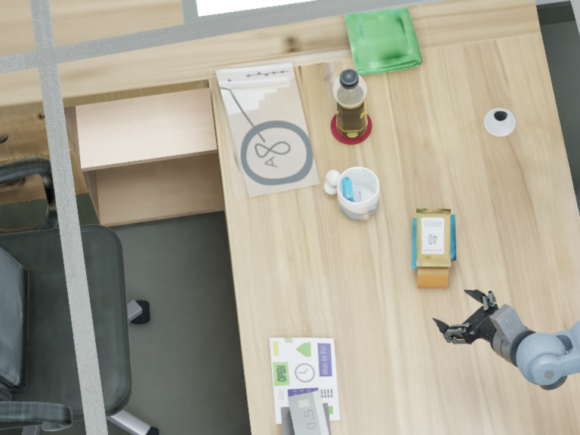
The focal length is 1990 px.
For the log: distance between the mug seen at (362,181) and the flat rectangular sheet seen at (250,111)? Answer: 0.32 m
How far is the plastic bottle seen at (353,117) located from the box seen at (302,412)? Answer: 0.71 m
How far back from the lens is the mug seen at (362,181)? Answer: 4.33 m
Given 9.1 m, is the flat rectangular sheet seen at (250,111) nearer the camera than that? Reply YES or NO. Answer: YES
